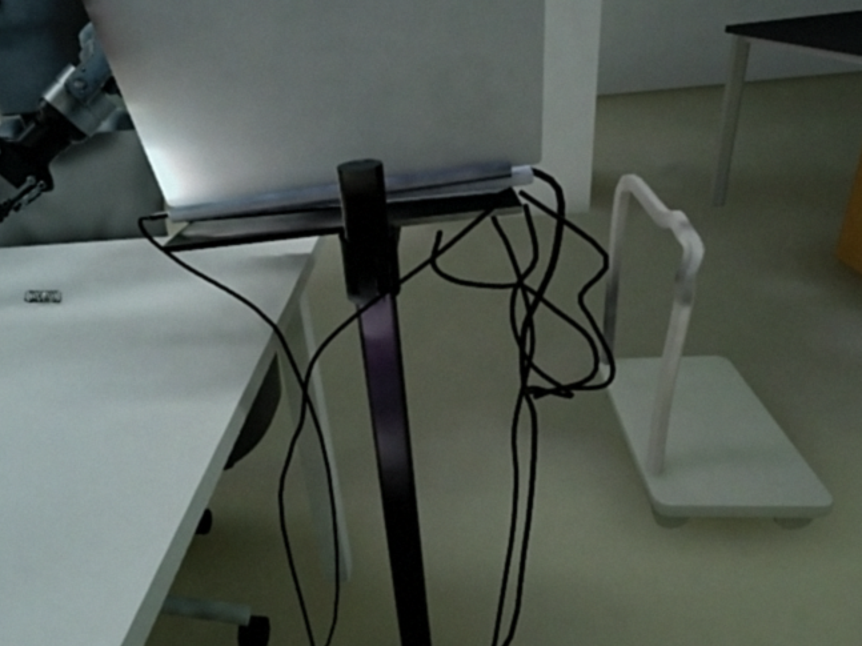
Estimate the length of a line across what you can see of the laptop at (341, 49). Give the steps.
Real size ≈ 36.1 cm
Edge pixels: (121, 94), (544, 9)
Apparent size = √((544 - 121)² + (94 - 9)²) = 431 px
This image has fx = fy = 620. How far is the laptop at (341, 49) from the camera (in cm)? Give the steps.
Depth = focal length × real size / apparent size = 620 × 36.1 / 431 = 51.9 cm
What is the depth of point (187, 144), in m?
0.572
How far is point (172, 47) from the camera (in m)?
0.515
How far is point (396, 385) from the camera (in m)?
0.566
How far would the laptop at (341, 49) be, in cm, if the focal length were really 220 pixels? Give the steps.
Depth = focal length × real size / apparent size = 220 × 36.1 / 431 = 18.4 cm
